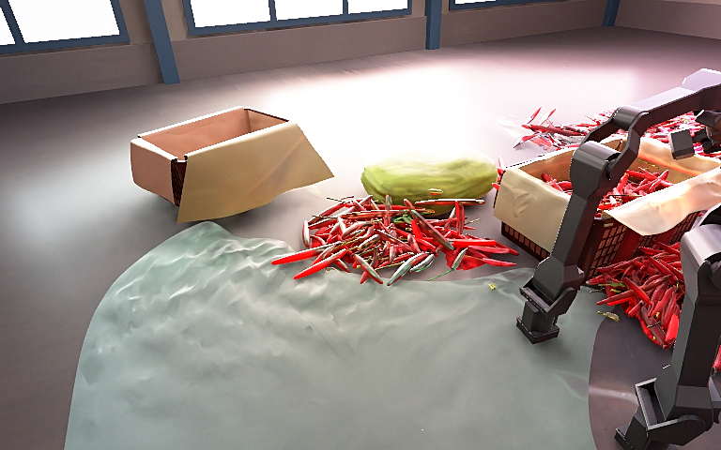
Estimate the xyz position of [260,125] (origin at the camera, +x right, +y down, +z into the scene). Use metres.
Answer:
(-0.385, -0.385, 1.726)

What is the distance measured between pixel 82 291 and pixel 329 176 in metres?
0.78

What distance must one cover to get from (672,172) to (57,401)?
1.55 metres

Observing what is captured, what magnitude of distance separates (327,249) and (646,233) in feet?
2.41

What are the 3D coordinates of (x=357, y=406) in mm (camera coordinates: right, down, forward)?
(-6, 332, 818)

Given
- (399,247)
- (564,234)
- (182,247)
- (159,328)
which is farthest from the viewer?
(182,247)

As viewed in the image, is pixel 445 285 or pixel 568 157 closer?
pixel 445 285

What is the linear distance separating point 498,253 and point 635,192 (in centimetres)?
39.8

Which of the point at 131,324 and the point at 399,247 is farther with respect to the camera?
the point at 399,247

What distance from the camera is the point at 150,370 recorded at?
90.6 centimetres

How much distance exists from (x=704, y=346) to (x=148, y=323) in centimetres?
103.3

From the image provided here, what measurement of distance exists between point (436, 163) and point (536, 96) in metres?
1.41

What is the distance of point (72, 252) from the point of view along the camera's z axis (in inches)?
50.58

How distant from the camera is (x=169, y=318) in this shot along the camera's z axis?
103.7cm

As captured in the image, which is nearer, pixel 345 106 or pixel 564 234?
pixel 564 234

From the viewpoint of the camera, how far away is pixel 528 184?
3.651 feet

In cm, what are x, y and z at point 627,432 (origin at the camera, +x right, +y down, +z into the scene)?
(42.7, 33.3, 71.6)

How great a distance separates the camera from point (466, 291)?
1082 mm

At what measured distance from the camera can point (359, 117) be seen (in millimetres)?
2246

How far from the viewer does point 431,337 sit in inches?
37.69

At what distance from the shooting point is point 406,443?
2.475 ft

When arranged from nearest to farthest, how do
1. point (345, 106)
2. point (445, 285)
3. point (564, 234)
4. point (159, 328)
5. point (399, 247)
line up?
point (564, 234)
point (159, 328)
point (445, 285)
point (399, 247)
point (345, 106)

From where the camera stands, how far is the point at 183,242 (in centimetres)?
130.3
